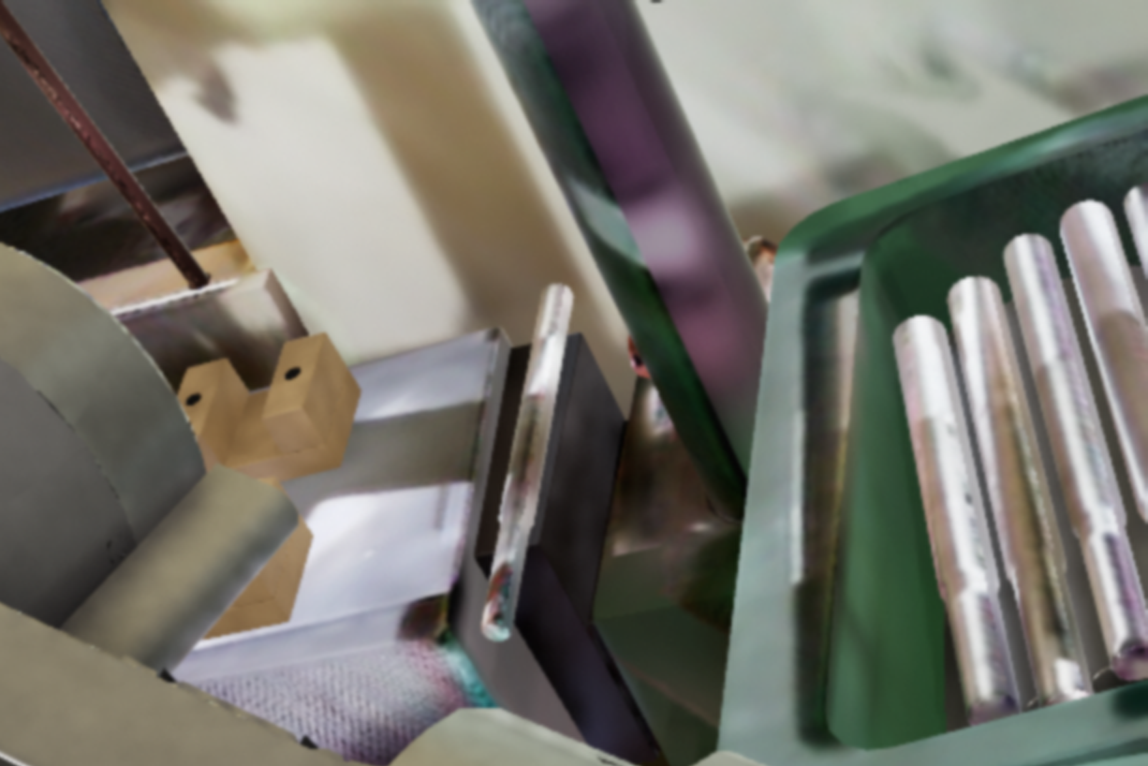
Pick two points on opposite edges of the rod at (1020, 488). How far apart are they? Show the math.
True span ≈ 1.2 cm
Endpoints: (989, 496), (1046, 482)
Span in the image = √((1046 - 989)² + (496 - 482)²) = 59 px
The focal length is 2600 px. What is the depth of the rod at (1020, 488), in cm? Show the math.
Distance from the camera = focal length × true span / span in the image = 2600 × 1.2 / 59 = 52.9 cm
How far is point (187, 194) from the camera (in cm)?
114.7
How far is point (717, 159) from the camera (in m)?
0.707
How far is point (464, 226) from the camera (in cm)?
73.7
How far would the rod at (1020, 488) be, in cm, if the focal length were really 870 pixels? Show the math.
Distance from the camera = focal length × true span / span in the image = 870 × 1.2 / 59 = 17.7 cm
